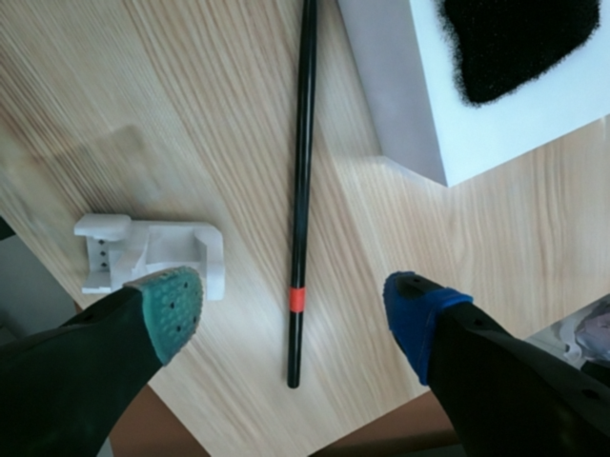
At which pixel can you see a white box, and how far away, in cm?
[411, 98], 16.6 cm

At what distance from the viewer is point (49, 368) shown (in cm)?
6.8

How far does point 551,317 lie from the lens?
1.170ft

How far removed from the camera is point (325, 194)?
241mm

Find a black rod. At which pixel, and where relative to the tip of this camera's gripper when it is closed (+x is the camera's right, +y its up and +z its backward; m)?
[308, 56], offset (0.006, 0.118, -0.072)

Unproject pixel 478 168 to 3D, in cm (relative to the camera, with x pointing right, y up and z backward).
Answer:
(9.1, 3.2, -17.1)

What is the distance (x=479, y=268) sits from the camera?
0.305 metres

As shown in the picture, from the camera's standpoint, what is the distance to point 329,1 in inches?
7.80

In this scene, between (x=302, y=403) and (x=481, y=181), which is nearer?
(x=481, y=181)

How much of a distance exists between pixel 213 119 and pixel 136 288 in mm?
141

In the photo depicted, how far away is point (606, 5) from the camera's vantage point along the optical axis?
0.160m

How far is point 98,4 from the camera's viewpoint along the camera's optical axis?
172 mm

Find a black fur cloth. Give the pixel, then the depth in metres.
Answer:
[493, 71], 0.152 metres

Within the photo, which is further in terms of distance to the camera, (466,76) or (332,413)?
(332,413)

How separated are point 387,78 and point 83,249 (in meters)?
0.215

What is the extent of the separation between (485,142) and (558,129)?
0.151 ft

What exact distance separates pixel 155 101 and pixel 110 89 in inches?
0.95

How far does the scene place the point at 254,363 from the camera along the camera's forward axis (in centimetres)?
27.9

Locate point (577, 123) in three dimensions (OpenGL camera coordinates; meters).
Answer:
(0.148, 0.057, -0.179)

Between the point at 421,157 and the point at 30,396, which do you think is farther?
the point at 421,157
